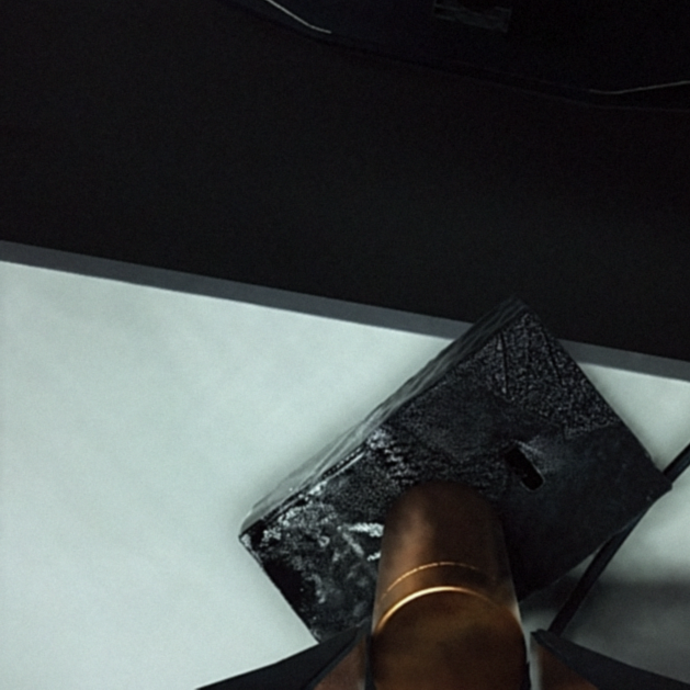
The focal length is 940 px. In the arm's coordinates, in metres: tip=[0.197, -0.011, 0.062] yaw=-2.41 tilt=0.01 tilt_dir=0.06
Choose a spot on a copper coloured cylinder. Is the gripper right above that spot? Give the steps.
Copper coloured cylinder: pixel (451, 506)
Spot straight below the gripper: (444, 551)
Offset right in the picture ~ 0.002 m
Offset up in the picture ~ 0.017 m
Picture right, in the arm's axes = (cos(yaw), sin(yaw)) = (cos(-2.41), sin(-2.41)) = (-0.744, -0.668)
Picture up, in the arm's axes = (-sin(yaw), cos(yaw)) = (0.668, -0.744)
Move = offset right * picture right + offset up * picture up = 0.002 * (-0.744, -0.668) + 0.017 * (0.668, -0.744) = (0.010, -0.014) m
Goal = tip + move = (0.197, -0.011) + (0.010, -0.014) = (0.207, -0.025) m
Distance to move = sqrt(0.010**2 + (-0.014)**2) = 0.017 m
Lined up (within 0.02 m)? 0.017 < 0.02, so yes
